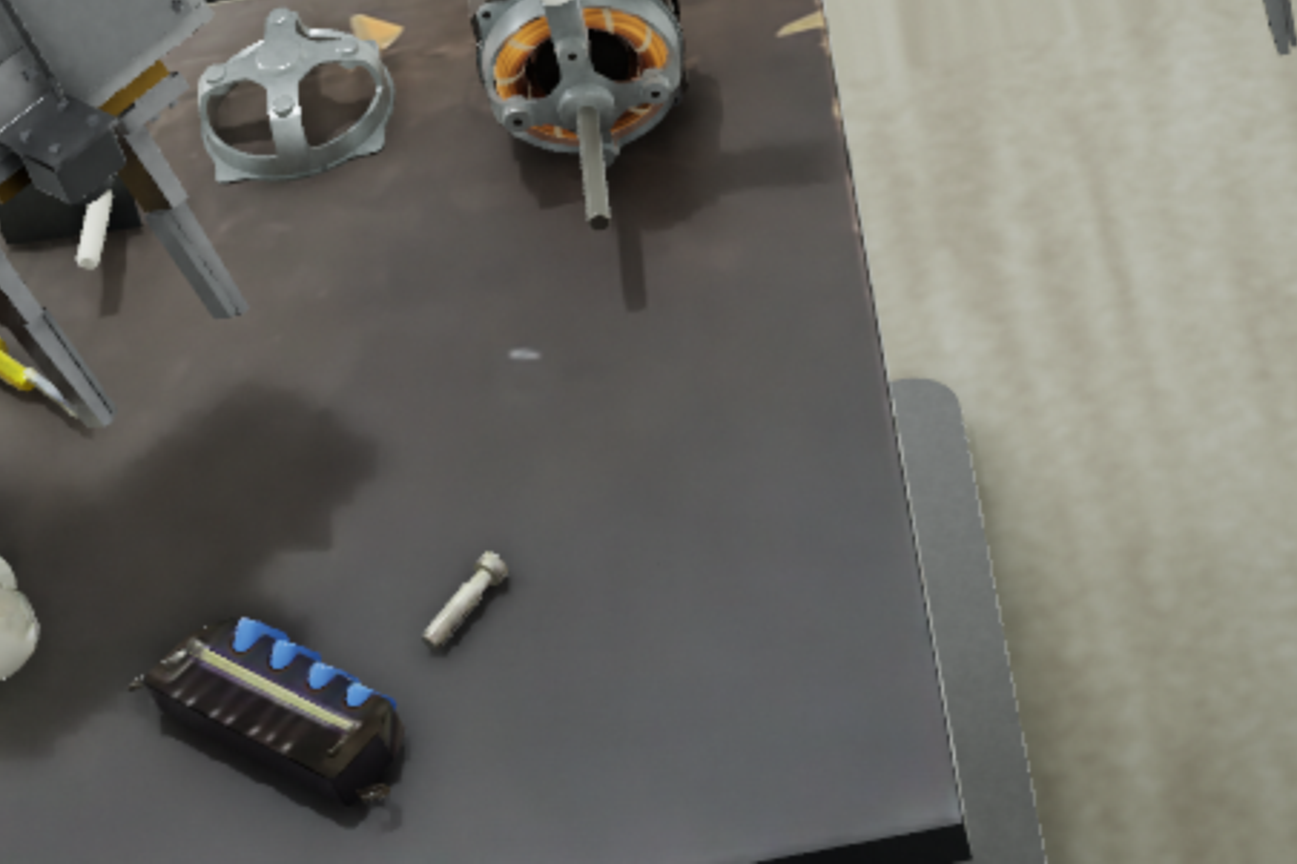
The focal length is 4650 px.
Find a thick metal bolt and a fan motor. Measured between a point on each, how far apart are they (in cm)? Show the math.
Thick metal bolt: at (469, 595), depth: about 152.9 cm
Fan motor: at (552, 58), depth: about 166.1 cm
Gap in the image plane: about 18.2 cm
Depth gap = 166.1 - 152.9 = 13.2 cm
Total distance = sqrt(gap in the image plane^2 + depth gap^2) = sqrt(18.2^2 + 13.2^2) = 22.5 cm
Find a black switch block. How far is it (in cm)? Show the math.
Location: (236, 701)
Opposite edges: (249, 756), (305, 649)
Span in the image = sqrt((305 - 249)^2 + (756 - 649)^2) = 121 px
Actual span: about 4.0 cm
Distance = focal length * actual span / span in the image = 4650 * 4.0 / 121 = 153.7 cm
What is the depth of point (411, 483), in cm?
158.3
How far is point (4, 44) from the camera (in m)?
1.481
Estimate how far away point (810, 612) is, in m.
1.503
